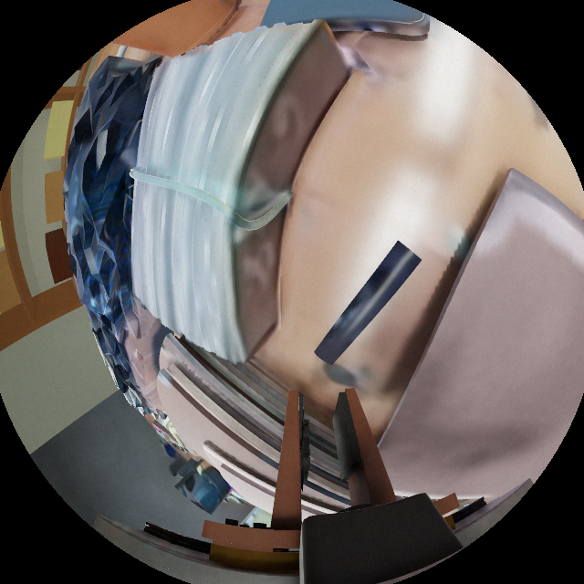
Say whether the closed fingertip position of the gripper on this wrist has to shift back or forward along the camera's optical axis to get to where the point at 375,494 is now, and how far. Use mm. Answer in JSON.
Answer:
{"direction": "back", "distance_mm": 51}

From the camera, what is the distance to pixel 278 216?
0.081 m

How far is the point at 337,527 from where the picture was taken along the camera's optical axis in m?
0.017

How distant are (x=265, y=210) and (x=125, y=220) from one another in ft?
0.297

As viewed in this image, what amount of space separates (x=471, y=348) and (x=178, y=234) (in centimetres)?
10.9

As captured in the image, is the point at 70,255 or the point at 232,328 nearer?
the point at 232,328

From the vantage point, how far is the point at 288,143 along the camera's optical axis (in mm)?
60

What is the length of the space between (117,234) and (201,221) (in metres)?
0.077

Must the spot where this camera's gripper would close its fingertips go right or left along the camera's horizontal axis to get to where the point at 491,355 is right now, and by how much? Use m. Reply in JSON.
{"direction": "right", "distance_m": 0.054}

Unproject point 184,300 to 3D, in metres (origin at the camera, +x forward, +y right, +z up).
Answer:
(0.082, -0.045, -0.004)

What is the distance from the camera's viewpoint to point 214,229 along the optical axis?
0.061 metres

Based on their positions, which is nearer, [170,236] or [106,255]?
[170,236]

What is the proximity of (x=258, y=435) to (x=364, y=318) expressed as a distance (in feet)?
0.296

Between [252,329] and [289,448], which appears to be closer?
[289,448]

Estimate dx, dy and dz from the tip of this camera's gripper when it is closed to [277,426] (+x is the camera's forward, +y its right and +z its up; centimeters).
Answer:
(0.7, -2.1, -1.7)

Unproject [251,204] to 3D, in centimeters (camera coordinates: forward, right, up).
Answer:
(6.3, -1.3, 2.8)

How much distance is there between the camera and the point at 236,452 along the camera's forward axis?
10.1cm

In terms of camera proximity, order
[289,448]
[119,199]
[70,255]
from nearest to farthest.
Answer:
[289,448]
[119,199]
[70,255]

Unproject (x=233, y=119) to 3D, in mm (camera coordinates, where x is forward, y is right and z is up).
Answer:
(44, -17, 49)

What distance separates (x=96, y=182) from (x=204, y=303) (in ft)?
0.328

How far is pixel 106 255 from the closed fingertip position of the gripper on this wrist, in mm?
152

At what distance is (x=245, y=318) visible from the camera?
80 millimetres

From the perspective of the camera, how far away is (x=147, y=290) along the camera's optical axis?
0.093 metres

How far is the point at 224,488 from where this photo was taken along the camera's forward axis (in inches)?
14.93

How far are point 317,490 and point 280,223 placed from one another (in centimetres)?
14.0

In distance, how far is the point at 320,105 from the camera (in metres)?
0.055

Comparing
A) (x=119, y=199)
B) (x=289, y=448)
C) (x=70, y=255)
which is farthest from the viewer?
(x=70, y=255)
